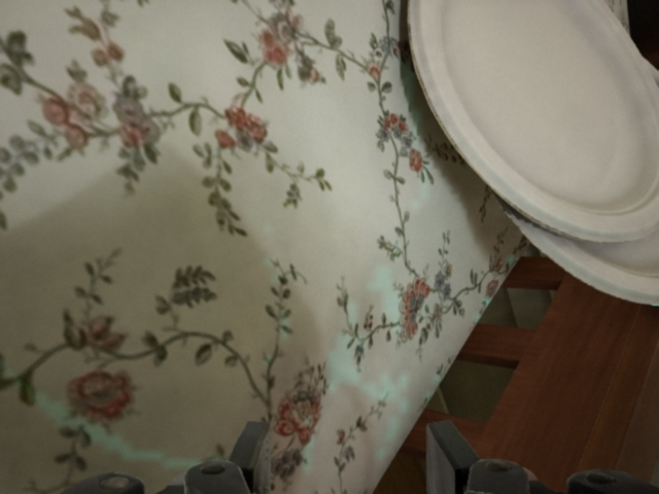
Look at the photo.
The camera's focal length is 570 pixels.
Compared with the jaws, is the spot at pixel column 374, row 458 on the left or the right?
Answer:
The spot at pixel column 374, row 458? right.
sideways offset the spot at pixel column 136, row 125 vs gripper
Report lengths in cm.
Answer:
From here, 8.7cm left.
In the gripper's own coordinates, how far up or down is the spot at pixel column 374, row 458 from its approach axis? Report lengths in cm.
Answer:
You'd move 7.4cm down.
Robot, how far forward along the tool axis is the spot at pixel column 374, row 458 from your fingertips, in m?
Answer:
Close to 0.194m.
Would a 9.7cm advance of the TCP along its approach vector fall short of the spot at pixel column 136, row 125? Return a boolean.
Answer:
false
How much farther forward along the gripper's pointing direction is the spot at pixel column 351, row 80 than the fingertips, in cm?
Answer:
The spot at pixel column 351, row 80 is 17.3cm ahead.
